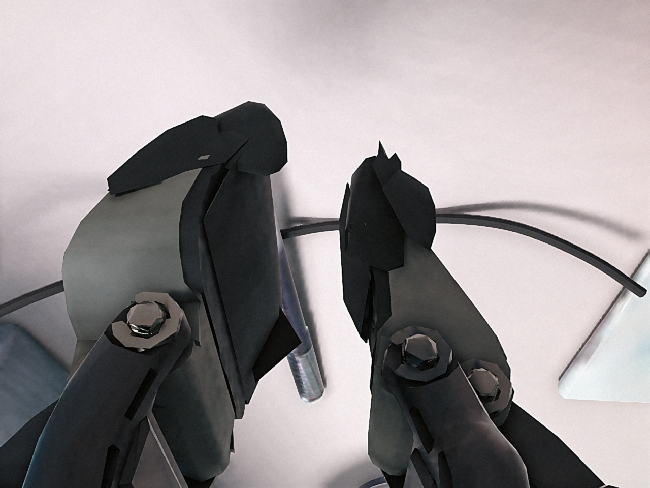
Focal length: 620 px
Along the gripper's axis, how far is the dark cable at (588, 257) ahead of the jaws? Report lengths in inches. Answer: 1.7 inches.
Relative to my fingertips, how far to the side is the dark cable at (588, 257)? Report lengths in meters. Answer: Right: 0.091 meters.
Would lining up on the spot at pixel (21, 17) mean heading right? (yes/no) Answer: No.
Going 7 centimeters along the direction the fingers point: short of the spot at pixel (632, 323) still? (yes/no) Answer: No.
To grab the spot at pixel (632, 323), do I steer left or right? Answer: Right.
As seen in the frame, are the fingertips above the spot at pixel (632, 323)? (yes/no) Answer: Yes.
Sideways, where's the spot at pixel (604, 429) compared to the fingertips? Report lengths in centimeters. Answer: Right: 14.3 centimeters.
